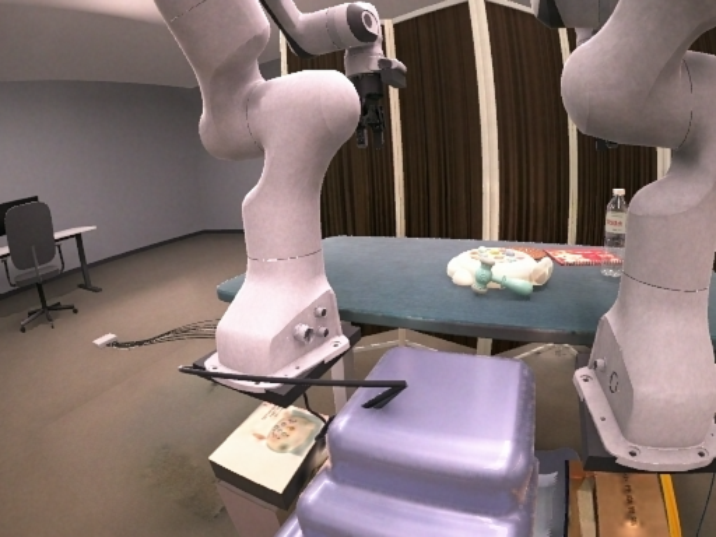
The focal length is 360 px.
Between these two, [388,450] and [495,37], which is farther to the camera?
[495,37]

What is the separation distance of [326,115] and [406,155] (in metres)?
1.346

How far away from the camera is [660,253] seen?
26.6 centimetres

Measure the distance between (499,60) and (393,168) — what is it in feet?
2.343

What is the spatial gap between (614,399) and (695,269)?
15.5 cm

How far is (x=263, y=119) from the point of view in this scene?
0.417m

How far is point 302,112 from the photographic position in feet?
1.301

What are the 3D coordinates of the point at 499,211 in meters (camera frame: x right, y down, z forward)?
(0.590, -0.236, 1.427)

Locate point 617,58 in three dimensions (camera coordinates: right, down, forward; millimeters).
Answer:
(229, -186, 227)

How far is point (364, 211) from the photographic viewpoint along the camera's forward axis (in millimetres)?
1722

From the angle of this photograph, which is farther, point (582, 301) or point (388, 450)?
point (582, 301)

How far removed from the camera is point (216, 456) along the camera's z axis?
0.667 meters

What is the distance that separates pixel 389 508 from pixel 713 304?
78.9cm

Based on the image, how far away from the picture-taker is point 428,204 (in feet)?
5.386

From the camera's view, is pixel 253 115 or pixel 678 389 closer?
pixel 678 389

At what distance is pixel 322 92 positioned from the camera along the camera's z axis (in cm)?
38.6

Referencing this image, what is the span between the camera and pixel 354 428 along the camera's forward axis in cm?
32.6

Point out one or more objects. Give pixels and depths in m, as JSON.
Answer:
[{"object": "green toy hammer", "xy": [485, 278], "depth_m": 0.704}, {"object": "red spiral calendar", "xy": [581, 259], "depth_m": 0.891}]
